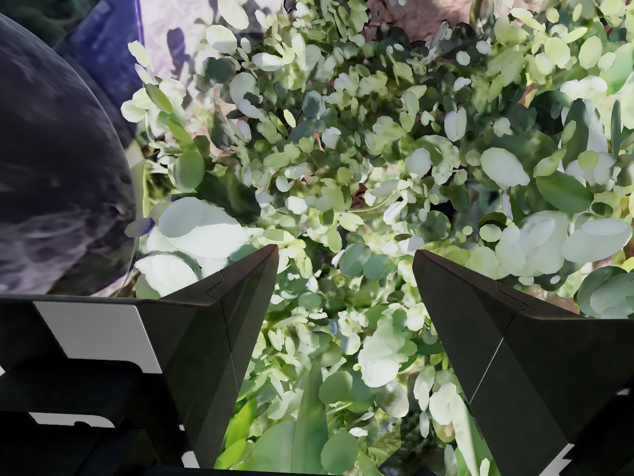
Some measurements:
- Looking at this photo, what's the depth of the spot at (x=372, y=180)? Answer in cm. Just the number.
= 18.0
- depth check: the spot at (x=449, y=374) vs the spot at (x=579, y=200), which is farther
= spot at (x=449, y=374)
- Tell me the distance from the viewpoint to the spot at (x=315, y=445). Answer in cm. Just the number.
= 11.6
- In this picture, how far from the camera is the small leafy weed near (x=324, y=232)? Answer in cm. Just the number.
= 12.6
- the depth at the spot at (x=359, y=441)? Answer in cm. Just the number.
= 13.5
- What is the distance between the camera and the spot at (x=597, y=30)? Answer in cm. Just the number.
= 15.3
